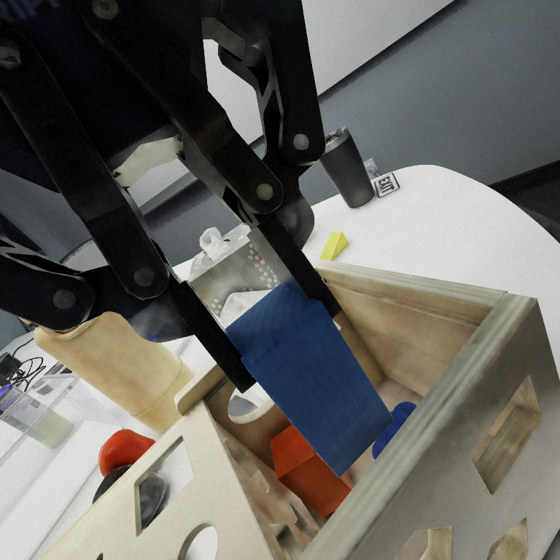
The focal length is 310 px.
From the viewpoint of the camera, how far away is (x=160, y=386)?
15.33 inches

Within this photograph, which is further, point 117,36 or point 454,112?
point 454,112

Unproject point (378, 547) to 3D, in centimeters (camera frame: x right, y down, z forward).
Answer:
(2.9, 7.8, 9.0)

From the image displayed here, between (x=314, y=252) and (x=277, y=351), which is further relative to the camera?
(x=314, y=252)

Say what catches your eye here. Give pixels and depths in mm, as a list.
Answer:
- yellow wedge block (335, 249): 513 mm
- exit sign square (386, 189): 607 mm
- dark tumbler (342, 166): 569 mm
- blue block (324, 397): 99 mm

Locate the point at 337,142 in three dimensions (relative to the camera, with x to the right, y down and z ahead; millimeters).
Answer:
(104, -246, 549)

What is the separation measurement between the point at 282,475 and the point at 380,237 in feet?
1.263

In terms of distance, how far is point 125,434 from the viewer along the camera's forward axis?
0.363 m

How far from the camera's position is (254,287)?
0.442 metres

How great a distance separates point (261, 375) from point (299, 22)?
10.4cm

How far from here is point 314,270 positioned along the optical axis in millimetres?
96

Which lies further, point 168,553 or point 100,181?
point 168,553

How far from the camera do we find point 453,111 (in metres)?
1.373

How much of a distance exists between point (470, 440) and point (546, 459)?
0.225 ft

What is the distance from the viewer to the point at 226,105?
5.491 ft

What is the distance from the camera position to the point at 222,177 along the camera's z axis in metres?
0.088

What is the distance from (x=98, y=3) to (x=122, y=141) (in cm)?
3.1

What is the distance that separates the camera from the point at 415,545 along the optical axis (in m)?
0.177
